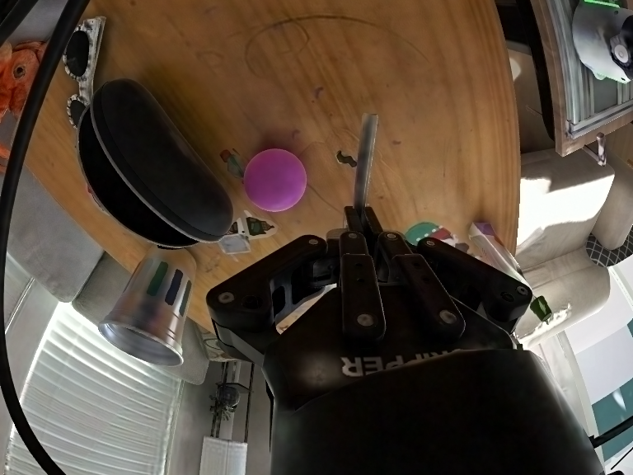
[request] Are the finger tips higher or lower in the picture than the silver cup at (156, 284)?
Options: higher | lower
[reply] higher
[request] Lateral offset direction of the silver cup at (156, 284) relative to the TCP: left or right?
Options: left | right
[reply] left
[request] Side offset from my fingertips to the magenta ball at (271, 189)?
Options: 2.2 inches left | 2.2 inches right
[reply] 2.2 inches left
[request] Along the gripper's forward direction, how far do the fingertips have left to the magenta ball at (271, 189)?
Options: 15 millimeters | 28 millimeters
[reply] 28 millimeters
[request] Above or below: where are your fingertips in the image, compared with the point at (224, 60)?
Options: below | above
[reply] below
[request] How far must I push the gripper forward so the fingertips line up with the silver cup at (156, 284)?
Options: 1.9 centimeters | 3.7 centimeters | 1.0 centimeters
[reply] 3.7 centimeters
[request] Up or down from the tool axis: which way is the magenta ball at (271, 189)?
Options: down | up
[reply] up
